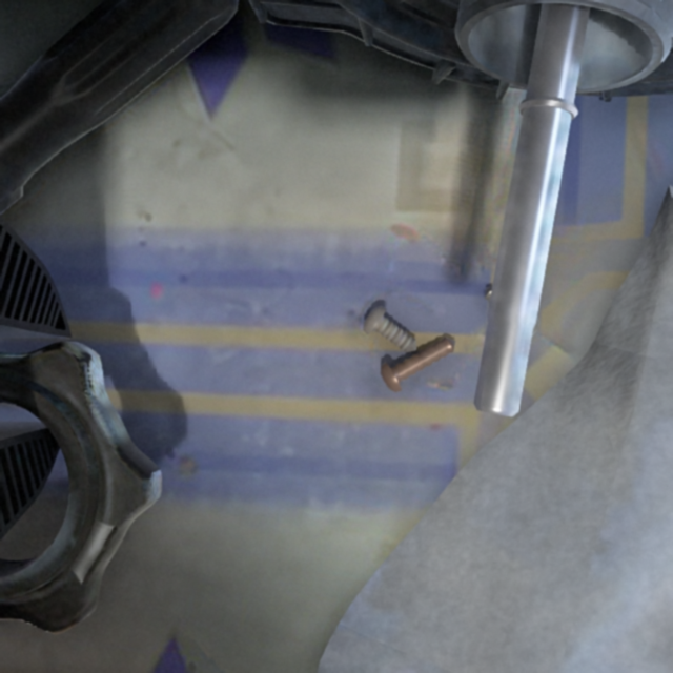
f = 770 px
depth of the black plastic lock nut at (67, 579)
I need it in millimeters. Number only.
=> 168
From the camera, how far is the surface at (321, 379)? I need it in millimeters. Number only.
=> 201
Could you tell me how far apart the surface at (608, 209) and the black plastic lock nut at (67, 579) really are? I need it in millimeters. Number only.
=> 156
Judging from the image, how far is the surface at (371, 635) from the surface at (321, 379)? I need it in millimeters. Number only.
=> 65
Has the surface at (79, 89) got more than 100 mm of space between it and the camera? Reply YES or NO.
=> YES.
